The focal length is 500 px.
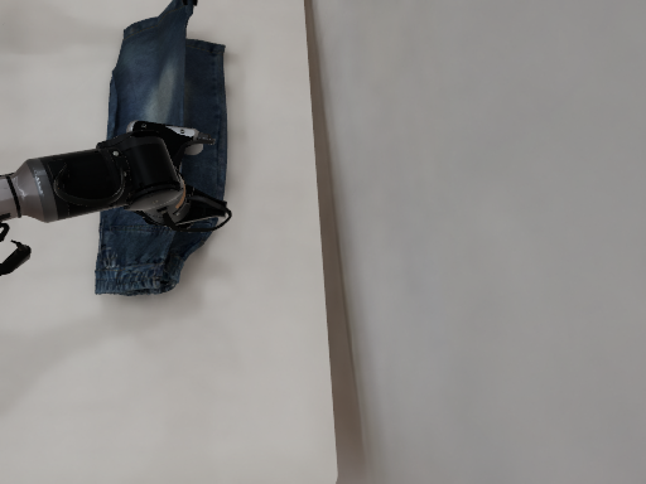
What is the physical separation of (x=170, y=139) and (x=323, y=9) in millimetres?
600

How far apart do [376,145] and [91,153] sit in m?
0.46

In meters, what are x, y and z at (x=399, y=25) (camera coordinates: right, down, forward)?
(0.106, -0.301, 0.700)

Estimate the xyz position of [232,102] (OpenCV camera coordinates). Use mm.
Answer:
(-171, -264, 952)

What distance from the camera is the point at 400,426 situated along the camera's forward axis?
2.400 ft

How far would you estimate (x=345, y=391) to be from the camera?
97.6 cm

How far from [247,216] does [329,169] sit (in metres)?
0.24

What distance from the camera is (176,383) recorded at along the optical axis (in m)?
0.75

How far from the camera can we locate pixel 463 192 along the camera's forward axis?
1.818 ft

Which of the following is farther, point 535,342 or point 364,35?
point 364,35

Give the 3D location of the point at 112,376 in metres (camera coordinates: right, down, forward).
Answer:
(-0.307, 0.197, 0.735)

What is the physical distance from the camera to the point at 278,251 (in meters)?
0.87

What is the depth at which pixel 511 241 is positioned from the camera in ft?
1.56

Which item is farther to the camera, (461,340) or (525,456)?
(461,340)

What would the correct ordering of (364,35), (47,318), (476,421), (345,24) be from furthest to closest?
(345,24), (364,35), (47,318), (476,421)

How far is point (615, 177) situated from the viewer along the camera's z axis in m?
0.36

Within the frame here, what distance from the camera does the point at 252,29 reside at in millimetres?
1026

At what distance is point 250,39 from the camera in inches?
39.96

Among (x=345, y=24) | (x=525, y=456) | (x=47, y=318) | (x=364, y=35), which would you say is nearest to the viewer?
(x=525, y=456)

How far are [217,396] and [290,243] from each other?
0.916 ft

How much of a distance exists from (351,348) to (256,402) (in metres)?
0.23

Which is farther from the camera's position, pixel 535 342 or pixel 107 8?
pixel 107 8

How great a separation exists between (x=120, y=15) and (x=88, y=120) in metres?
0.24
